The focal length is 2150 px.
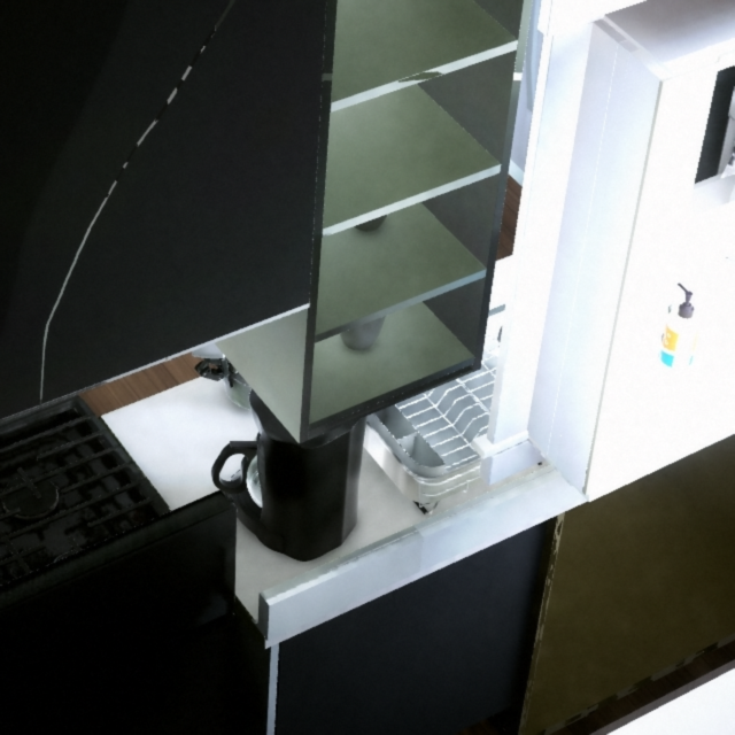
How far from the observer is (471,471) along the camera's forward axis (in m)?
4.064

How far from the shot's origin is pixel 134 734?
3998 mm

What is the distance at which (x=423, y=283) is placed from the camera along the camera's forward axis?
3.545m

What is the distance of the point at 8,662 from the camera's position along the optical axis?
364.1 centimetres

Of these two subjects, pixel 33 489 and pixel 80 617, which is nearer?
pixel 80 617

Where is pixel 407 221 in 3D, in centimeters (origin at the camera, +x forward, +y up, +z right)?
(365.8, 25.0, 6.8)

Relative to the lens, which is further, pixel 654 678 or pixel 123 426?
pixel 654 678

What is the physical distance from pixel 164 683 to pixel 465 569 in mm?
642

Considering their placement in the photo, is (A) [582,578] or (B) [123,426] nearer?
(B) [123,426]

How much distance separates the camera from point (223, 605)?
153.74 inches

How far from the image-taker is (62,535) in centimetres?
407.2

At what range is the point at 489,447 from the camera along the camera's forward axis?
3906mm

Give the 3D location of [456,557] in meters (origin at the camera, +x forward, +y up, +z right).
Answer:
(4.096, -0.363, 0.170)

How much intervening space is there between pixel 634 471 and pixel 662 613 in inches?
48.11

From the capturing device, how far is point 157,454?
4204 millimetres

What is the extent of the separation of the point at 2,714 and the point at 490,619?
1.100 m

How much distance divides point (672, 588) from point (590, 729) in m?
0.409
